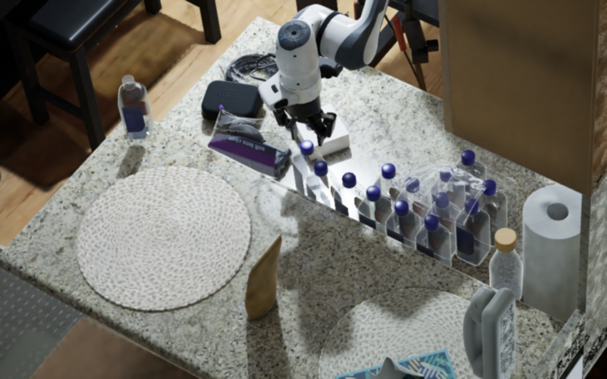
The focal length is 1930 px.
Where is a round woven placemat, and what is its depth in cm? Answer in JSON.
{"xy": [148, 253], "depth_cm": 416.0}
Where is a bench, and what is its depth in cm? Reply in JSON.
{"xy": [83, 26], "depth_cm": 525.6}
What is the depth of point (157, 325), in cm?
404.6
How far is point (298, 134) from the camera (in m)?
4.461
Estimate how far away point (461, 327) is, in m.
3.970
